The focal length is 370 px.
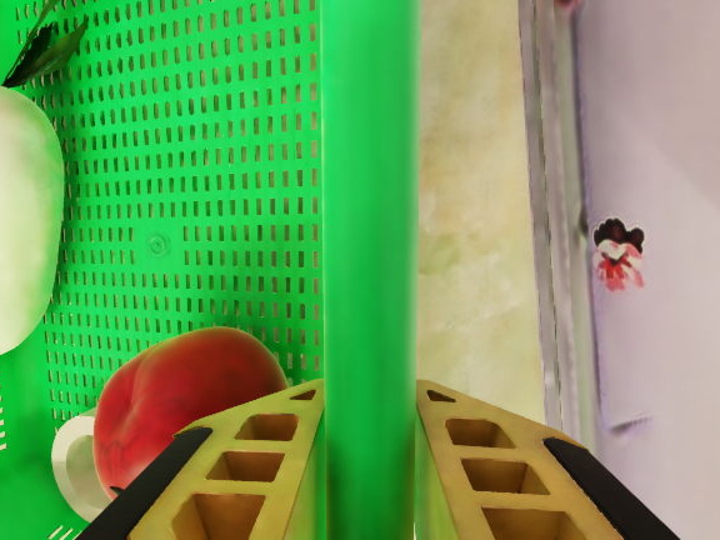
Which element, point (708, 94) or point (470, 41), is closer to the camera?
point (708, 94)

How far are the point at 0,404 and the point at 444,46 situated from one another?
307mm

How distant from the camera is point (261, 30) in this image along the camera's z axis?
0.159 metres

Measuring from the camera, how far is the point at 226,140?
0.167 meters

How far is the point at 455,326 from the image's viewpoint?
0.643ft

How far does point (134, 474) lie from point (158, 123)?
0.496ft

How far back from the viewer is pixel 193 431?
0.217ft

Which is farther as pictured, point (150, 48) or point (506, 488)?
point (150, 48)

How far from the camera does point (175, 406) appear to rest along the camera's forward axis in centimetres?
11.0

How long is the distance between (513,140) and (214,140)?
0.140m

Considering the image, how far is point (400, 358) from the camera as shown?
63mm

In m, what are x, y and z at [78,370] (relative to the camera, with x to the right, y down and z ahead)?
(-0.161, 0.057, 0.202)

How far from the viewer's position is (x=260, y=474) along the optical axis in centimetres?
6.4

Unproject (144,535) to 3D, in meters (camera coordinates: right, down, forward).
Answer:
(-0.026, 0.032, 0.043)

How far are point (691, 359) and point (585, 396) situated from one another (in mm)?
109

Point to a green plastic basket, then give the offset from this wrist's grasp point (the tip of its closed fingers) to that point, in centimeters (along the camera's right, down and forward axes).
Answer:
[388, 161], offset (0.2, -4.9, -3.9)

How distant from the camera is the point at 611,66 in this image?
0.187 meters
